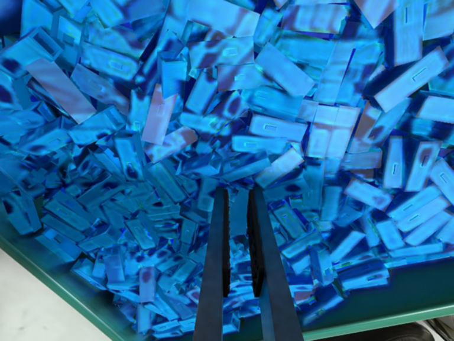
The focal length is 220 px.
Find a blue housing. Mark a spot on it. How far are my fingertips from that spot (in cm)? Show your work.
Where the fingertips would meet: at (237, 204), depth ≈ 12.3 cm
Blue housing: at (250, 161), depth ≈ 11.0 cm
Forward = object depth − fingertip depth = 11.0 − 12.3 = -1.3 cm
Right of the fingertips ≈ 0.6 cm
Down from the fingertips ≈ -2.3 cm
Total distance = √(forward² + right² + down²) = √((-1.3)² + 0.6² + (-2.3)²) = 2.7 cm
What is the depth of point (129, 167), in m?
0.109
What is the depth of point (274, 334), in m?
0.064
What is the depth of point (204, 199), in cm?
12.4
